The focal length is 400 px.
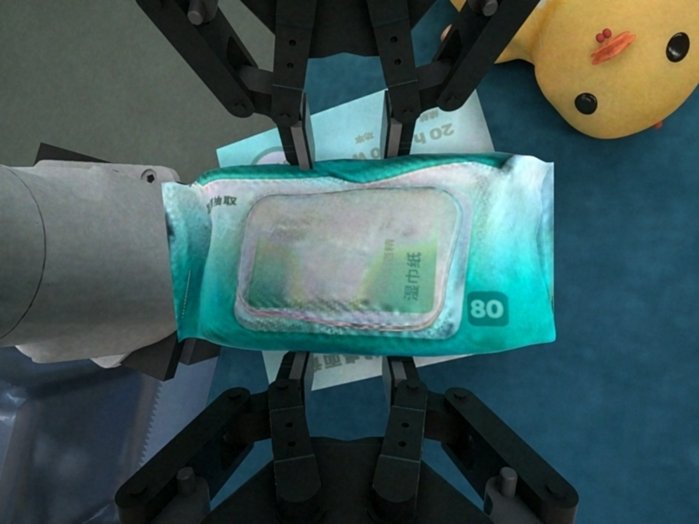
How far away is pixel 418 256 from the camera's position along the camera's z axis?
0.590ft

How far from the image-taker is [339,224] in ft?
0.622

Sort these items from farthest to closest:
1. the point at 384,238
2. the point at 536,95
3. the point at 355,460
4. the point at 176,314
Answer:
the point at 536,95, the point at 176,314, the point at 384,238, the point at 355,460

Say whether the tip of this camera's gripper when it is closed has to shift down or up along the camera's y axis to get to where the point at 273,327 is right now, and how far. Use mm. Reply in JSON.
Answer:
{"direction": "up", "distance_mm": 20}

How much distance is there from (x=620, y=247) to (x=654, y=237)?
0.023 metres

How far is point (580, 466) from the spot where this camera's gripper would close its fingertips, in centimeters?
21.1

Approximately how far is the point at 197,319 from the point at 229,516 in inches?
5.15

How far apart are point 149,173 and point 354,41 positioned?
285 millimetres

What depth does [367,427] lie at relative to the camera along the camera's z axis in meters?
0.324

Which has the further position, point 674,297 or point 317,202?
point 674,297

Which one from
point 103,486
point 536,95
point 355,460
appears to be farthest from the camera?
point 103,486

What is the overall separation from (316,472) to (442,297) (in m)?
0.093

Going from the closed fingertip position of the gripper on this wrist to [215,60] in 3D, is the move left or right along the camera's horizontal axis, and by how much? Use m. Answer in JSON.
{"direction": "left", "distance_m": 0.049}

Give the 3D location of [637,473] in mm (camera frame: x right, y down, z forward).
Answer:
(203, 149, 284)

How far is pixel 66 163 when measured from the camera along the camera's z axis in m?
0.381

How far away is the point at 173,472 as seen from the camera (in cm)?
12.3

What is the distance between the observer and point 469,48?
0.487 feet

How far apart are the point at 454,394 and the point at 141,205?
26.4 centimetres

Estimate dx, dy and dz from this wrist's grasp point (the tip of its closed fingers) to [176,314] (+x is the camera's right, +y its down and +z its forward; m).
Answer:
(-0.096, -0.022, 0.021)

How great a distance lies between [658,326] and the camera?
0.287m

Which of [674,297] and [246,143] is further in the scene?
[674,297]

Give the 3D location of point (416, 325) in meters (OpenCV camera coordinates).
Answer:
(0.030, 0.028, 0.178)

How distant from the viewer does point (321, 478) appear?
0.122 metres

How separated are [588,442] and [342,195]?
259 mm

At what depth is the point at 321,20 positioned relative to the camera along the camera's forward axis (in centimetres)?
13.8

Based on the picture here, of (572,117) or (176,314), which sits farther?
(572,117)

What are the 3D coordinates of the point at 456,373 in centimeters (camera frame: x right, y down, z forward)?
(8.3, 8.6, 31.2)
